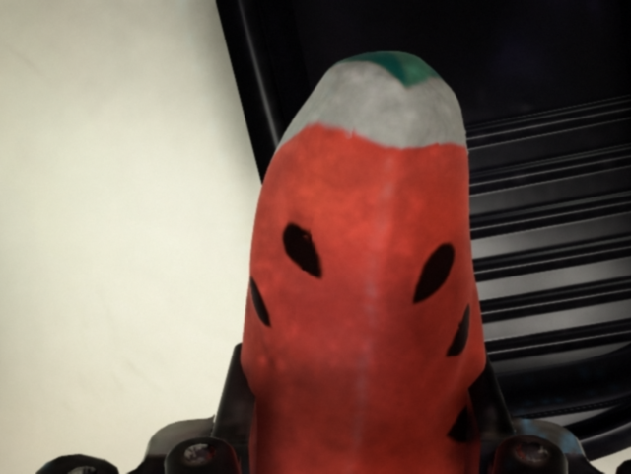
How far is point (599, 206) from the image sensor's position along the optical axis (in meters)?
0.288

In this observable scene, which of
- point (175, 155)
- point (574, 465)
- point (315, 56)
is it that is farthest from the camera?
point (175, 155)

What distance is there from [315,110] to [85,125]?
0.209 metres

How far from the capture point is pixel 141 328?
13.11 inches

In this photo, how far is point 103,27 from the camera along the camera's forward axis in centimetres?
29.7

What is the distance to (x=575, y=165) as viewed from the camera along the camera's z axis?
0.934 ft

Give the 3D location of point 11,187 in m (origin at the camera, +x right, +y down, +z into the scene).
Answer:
(-0.123, -0.020, 0.321)

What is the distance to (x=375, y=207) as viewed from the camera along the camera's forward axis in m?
0.117

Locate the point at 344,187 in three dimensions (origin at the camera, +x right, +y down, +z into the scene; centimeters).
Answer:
(0.4, -0.7, 11.7)

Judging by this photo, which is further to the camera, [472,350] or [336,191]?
[472,350]

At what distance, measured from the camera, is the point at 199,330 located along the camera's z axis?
330 millimetres

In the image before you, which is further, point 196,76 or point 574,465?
point 196,76

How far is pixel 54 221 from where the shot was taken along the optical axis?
1.061 feet

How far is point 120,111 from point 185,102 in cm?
2.6

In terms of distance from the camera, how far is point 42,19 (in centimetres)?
29.9

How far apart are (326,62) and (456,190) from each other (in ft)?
0.569
